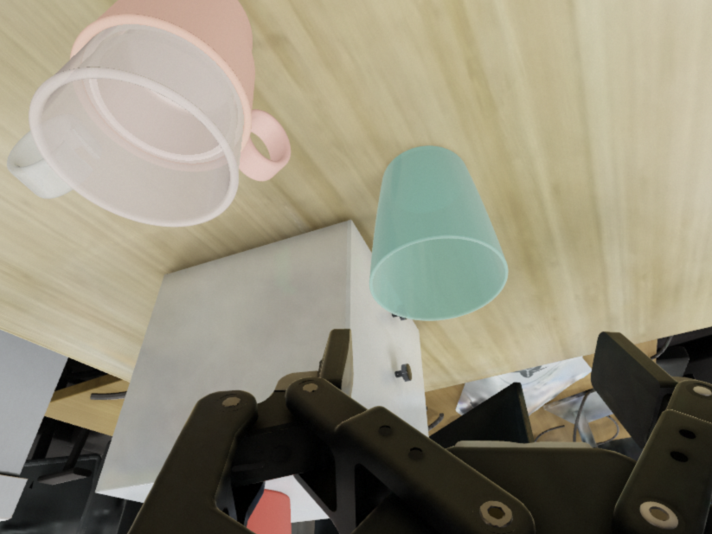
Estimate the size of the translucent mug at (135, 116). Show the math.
True span ~ 6.6 cm
Edge pixels: (112, 212), (158, 28)
Apparent span = sqrt((158 - 112)**2 + (212 - 28)**2) = 190 px
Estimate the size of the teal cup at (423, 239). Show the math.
True span ~ 10.1 cm
Edge pixels: (393, 160), (454, 317)
Apparent span = sqrt((454 - 393)**2 + (317 - 160)**2) = 168 px
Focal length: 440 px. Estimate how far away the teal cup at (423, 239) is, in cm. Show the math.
Distance from the camera = focal length * true span / apparent span = 440 * 10.1 / 168 = 26.5 cm
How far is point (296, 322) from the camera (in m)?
0.273
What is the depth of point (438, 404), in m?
1.071
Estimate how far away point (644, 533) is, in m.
0.066
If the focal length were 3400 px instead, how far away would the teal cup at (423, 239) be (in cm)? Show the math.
Distance from the camera = focal length * true span / apparent span = 3400 * 10.1 / 168 = 204.4 cm
